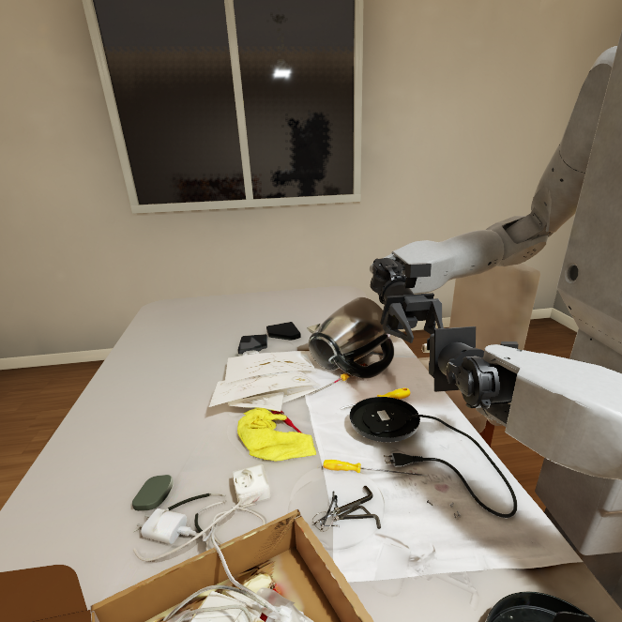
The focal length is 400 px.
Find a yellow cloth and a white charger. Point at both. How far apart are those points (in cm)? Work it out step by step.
Yellow cloth: at (295, 444), depth ≈ 80.8 cm
White charger: at (159, 529), depth ≈ 61.7 cm
Gap in the image plane ≈ 21.7 cm
Depth gap = 80.8 - 61.7 = 19.1 cm
Distance = √(gap in the image plane² + depth gap²) = √(21.7² + 19.1²) = 28.9 cm
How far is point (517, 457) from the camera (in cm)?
181.7
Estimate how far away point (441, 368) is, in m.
0.627
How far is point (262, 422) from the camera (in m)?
0.844
